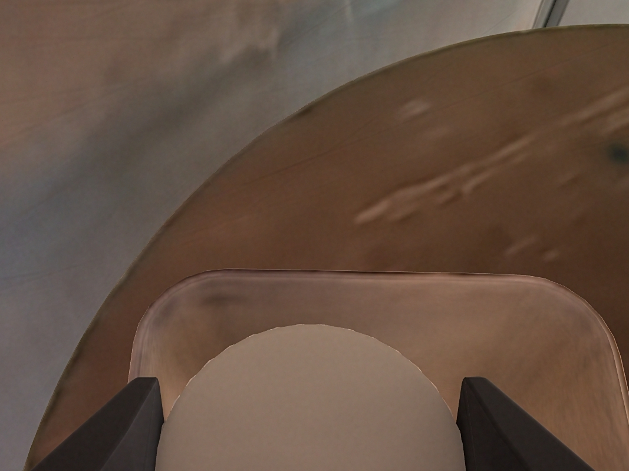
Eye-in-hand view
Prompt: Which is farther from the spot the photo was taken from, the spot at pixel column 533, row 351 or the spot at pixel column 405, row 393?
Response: The spot at pixel column 533, row 351

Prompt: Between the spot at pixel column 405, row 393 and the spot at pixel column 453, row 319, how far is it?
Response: ~3.9 inches

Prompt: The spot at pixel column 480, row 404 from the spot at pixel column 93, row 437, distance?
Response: ~1.7 inches

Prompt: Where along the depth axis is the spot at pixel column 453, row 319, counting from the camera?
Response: ~7.7 inches

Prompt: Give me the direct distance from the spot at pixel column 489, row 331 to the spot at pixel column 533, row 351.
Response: ~0.5 inches

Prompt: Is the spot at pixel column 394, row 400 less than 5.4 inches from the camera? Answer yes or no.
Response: Yes

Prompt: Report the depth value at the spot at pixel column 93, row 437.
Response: ~3.0 inches

